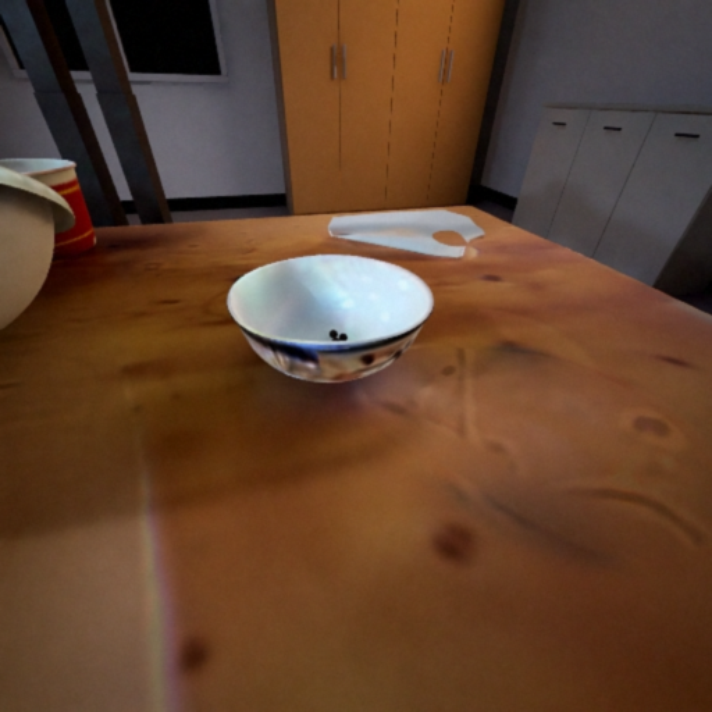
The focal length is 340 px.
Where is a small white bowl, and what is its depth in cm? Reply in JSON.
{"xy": [324, 298], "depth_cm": 24.2}
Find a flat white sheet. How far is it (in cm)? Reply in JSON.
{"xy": [415, 225], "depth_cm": 44.0}
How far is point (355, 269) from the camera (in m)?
0.239
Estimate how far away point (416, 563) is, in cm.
12.2
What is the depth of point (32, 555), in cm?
12.2
